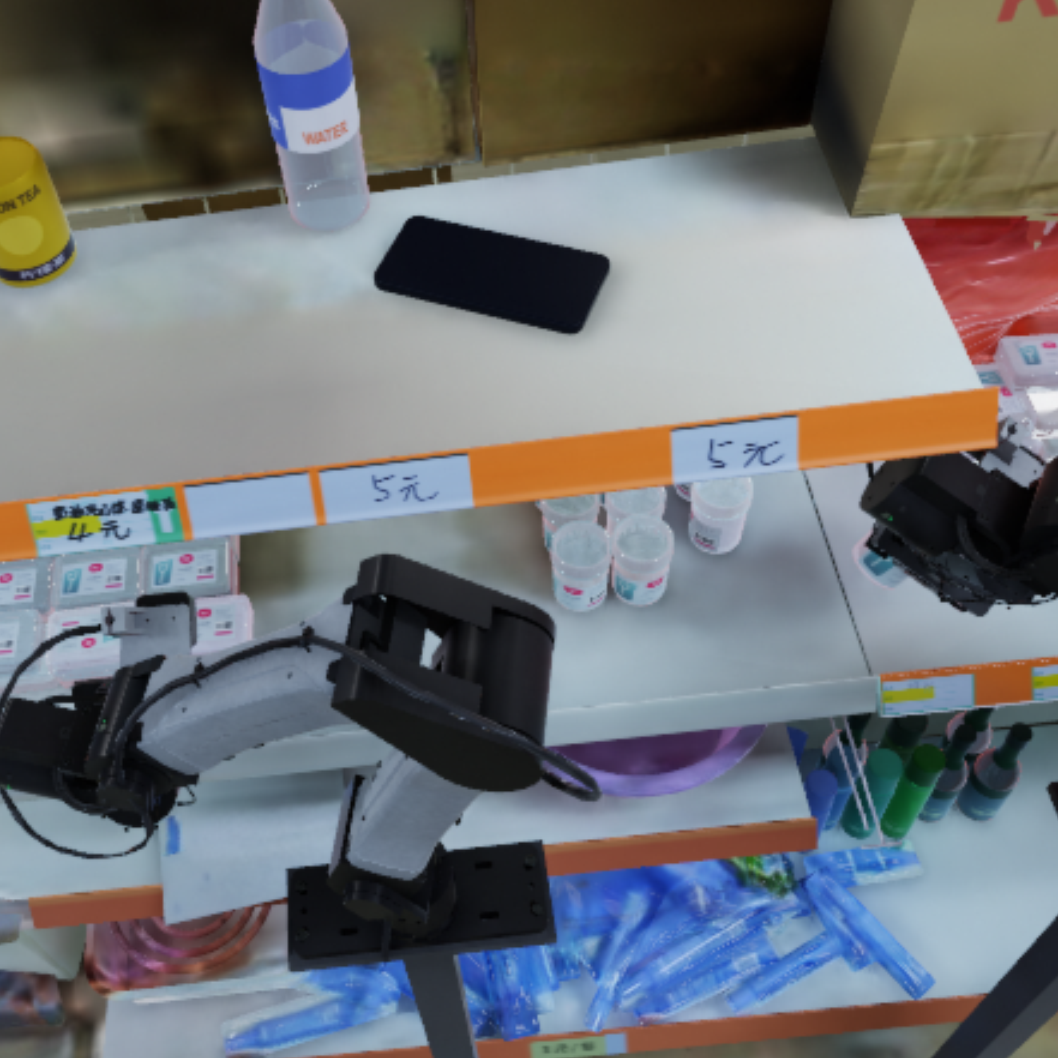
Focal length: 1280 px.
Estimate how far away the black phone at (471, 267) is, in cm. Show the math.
True span ≈ 15.7 cm
Edges: (389, 248), (596, 297)
Span in pixels = sqrt((596 - 389)^2 + (297 - 248)^2) = 213 px
Depth = focal length * true span / span in pixels = 1280 * 15.7 / 213 = 94.3 cm
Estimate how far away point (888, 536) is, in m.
0.981
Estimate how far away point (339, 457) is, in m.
0.828
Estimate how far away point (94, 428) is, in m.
0.864
